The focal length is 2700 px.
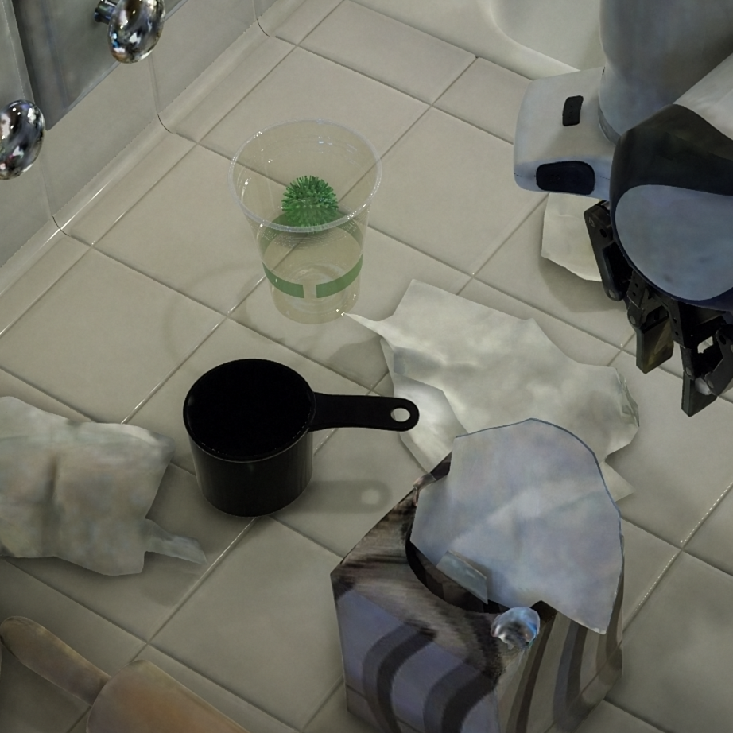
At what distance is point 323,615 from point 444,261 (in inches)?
11.15

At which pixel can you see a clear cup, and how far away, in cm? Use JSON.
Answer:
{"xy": [311, 274], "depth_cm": 165.1}

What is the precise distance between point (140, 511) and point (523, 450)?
1.025 feet

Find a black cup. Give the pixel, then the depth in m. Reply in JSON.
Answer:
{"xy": [261, 405], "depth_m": 1.630}

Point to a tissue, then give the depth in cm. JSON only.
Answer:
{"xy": [506, 518], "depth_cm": 137.9}

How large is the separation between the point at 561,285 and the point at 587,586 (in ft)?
1.244

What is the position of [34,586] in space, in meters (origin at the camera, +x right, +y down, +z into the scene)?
(-0.194, 0.129, 1.581)

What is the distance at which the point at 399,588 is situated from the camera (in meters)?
1.406

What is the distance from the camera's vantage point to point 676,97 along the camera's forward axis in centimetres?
130.5

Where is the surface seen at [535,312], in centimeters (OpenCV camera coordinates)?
(10.6, -3.4, 169.6)

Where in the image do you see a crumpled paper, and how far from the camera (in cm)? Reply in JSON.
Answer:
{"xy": [37, 481], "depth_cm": 160.0}

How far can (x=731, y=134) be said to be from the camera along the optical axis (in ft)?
3.933

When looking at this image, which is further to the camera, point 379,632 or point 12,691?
point 12,691

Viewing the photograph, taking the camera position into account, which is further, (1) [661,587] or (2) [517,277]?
(2) [517,277]

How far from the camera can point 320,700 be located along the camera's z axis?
151.9 centimetres

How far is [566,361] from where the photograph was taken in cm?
165.6

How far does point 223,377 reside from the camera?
160.5cm

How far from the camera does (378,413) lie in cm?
157.4

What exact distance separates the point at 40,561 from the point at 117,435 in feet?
0.303

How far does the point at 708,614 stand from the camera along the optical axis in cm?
154.0
